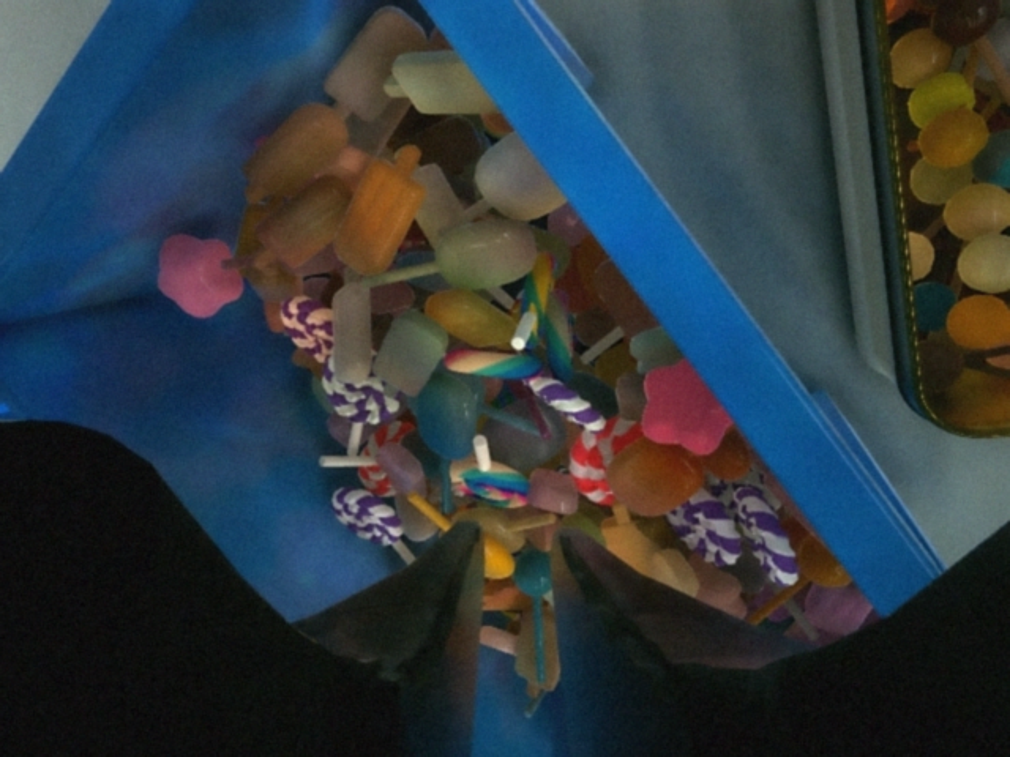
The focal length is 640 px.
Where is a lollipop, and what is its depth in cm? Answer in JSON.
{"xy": [472, 261], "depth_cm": 14.8}
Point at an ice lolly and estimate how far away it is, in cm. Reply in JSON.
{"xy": [349, 302], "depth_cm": 16.9}
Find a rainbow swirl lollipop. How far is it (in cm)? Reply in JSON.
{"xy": [507, 492], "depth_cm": 17.5}
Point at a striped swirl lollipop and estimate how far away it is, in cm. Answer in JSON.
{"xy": [379, 524], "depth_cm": 19.6}
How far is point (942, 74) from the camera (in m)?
0.161
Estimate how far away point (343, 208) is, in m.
0.163
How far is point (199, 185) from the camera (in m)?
0.163
